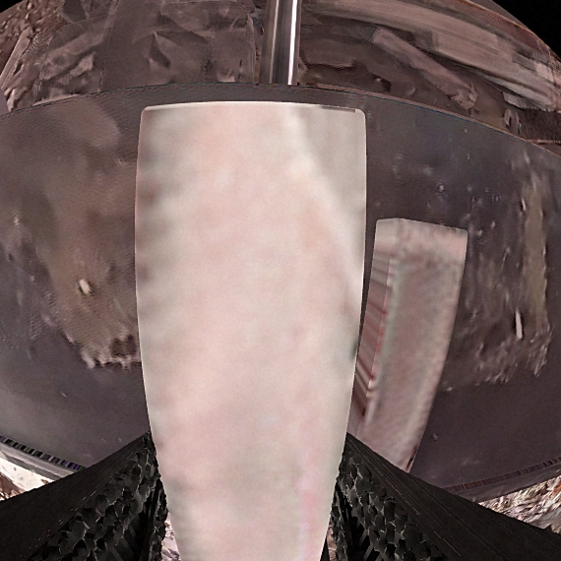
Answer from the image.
The direct distance between the wooden offcut seen at (227, 185) and point (106, 71) works out to 35.2 centimeters.
Point (327, 360) has a depth from the camera of 6.9 centimeters.
Of point (106, 71) and the wooden offcut seen at (227, 185), the shallower in depth is the wooden offcut seen at (227, 185).
